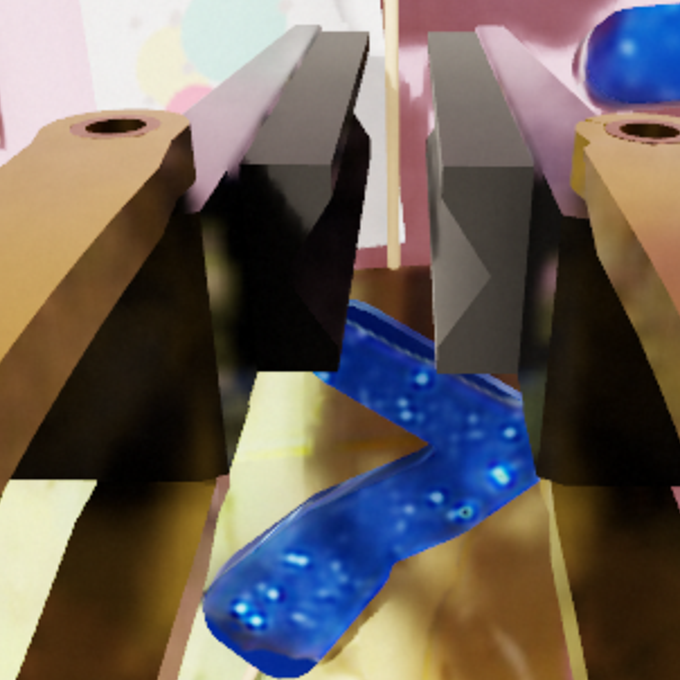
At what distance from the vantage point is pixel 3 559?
0.151 metres

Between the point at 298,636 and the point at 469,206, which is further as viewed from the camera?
the point at 298,636

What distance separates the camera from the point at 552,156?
2.50 inches

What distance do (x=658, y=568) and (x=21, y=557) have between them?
0.125 metres

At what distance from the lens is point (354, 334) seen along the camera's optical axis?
13.0cm

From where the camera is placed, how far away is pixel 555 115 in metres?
0.074

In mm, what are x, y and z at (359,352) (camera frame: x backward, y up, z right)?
(-130, -2, 3)

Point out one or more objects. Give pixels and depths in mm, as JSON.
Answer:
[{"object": "blue glitter number seven", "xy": [399, 516], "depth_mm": 134}]

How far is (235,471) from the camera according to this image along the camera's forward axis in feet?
0.475

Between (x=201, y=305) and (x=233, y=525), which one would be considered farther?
(x=233, y=525)

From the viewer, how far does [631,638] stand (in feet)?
0.167

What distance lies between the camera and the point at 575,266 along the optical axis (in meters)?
0.053

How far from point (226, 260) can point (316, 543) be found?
0.274ft

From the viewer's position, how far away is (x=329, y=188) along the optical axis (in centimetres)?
6.6

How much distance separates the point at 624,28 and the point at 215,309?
0.073 m

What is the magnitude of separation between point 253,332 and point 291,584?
7.5cm

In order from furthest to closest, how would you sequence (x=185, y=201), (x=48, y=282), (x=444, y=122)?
1. (x=444, y=122)
2. (x=185, y=201)
3. (x=48, y=282)

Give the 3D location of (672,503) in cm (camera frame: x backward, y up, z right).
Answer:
(-6.1, -1.2, 2.5)
